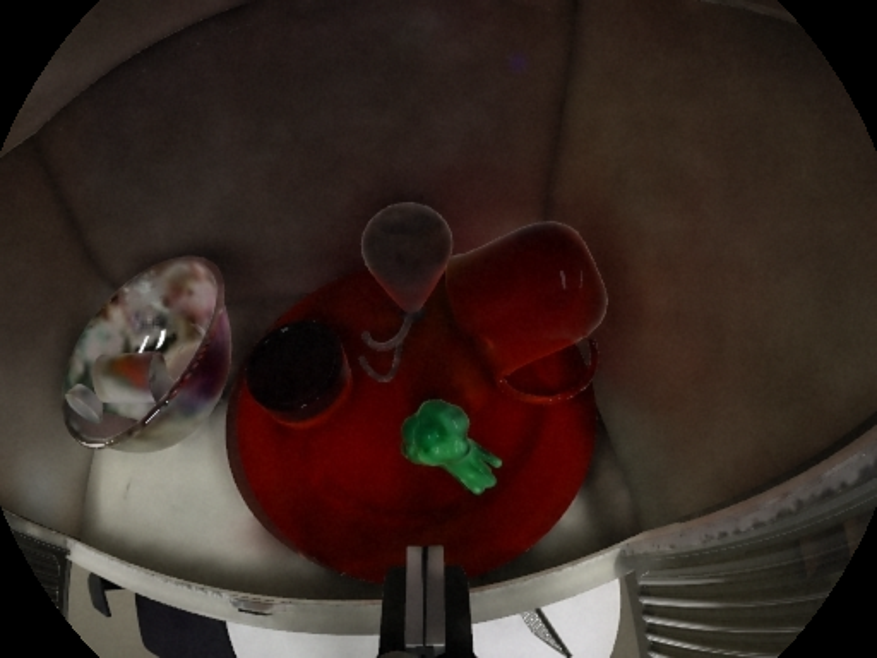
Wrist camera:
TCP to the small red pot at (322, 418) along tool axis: 3.9 inches
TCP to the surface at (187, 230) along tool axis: 6.5 inches
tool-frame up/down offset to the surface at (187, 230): up: 4.7 inches
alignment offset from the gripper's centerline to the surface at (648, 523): right: 5.4 inches, down: 2.6 inches
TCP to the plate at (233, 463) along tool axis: 3.1 inches
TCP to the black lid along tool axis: 4.1 inches
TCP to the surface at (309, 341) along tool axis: 4.8 inches
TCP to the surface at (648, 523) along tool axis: 1.8 inches
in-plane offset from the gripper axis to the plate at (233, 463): left: 5.3 inches, down: 1.6 inches
